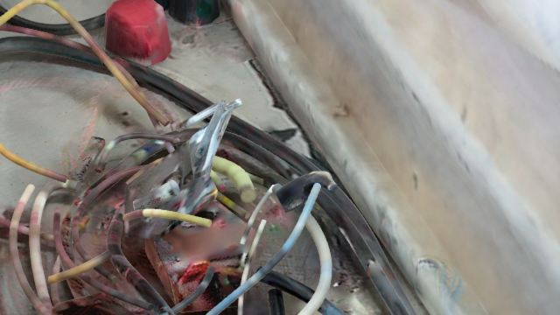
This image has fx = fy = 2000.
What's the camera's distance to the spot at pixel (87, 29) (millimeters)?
873 millimeters
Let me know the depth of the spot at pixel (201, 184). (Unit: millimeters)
723 millimeters
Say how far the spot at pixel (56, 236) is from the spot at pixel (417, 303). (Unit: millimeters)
136 millimeters
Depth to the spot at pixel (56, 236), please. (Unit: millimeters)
738 millimeters
